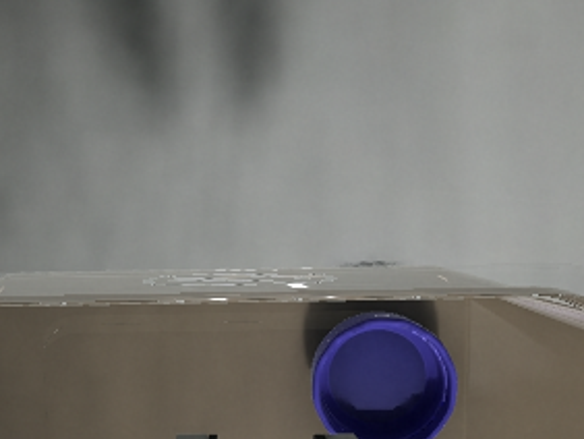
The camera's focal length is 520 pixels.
Prompt: Give me the range from the camera to the spot at (423, 382). Measure in m. Number only.
Response: 0.159

Prompt: How far is the spot at (560, 247) away from the purple bottle cap at (392, 392), in m? Number only.
Response: 0.064

Prompt: what's the real distance the spot at (336, 185) to the spot at (417, 129)
Measure in m. Number only.
Response: 0.028

Prompt: Estimate depth: the purple bottle cap at (392, 392). Measure in m. Number only.
Response: 0.158

